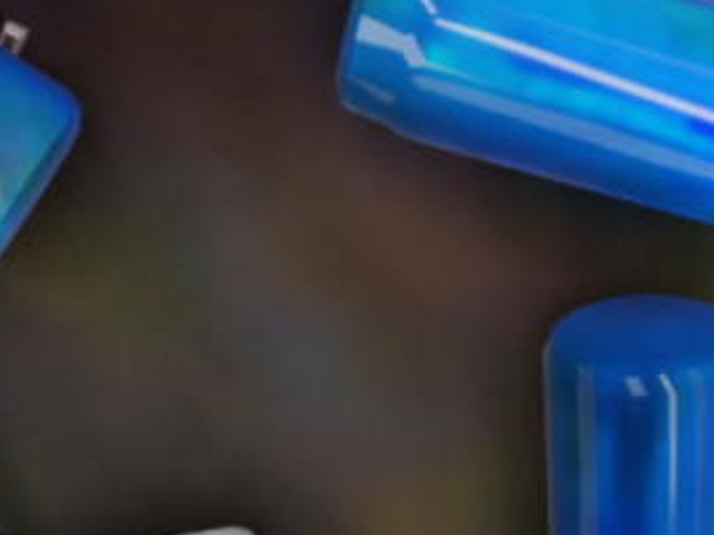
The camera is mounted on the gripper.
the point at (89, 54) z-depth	14 centimetres
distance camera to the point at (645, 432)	12 centimetres
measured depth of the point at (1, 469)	15 centimetres
